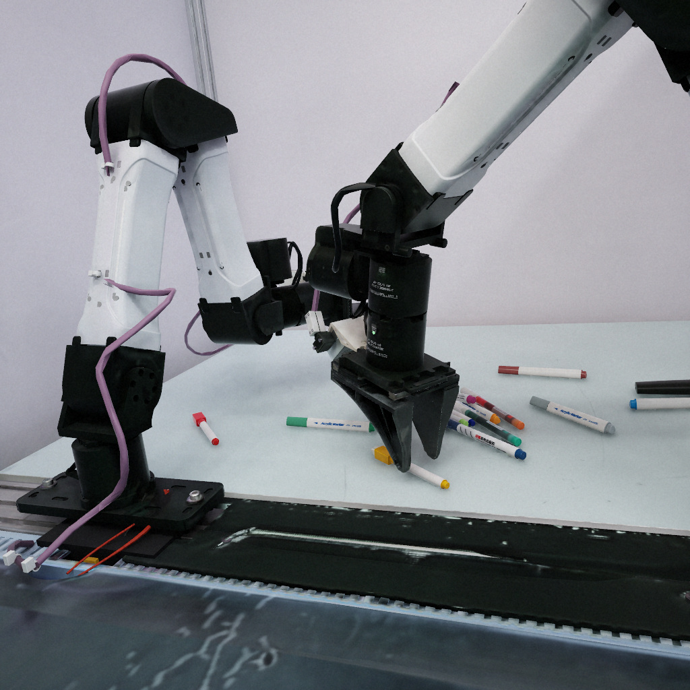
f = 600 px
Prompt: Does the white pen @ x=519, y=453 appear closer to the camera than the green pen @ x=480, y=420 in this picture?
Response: yes

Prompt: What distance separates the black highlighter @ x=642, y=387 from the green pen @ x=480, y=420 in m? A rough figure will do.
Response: About 0.22 m apart.

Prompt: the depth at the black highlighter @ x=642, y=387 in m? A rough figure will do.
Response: Estimated at 0.75 m.

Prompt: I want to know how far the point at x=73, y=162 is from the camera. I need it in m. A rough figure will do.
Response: Estimated at 0.94 m.

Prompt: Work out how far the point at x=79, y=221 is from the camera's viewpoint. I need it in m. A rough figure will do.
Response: The depth is 0.95 m.

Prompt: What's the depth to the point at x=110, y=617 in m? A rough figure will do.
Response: About 0.43 m.

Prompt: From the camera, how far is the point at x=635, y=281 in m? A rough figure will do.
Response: The point at x=635, y=281 sits about 1.10 m away.

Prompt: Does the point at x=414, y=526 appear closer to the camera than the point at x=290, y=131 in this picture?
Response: yes

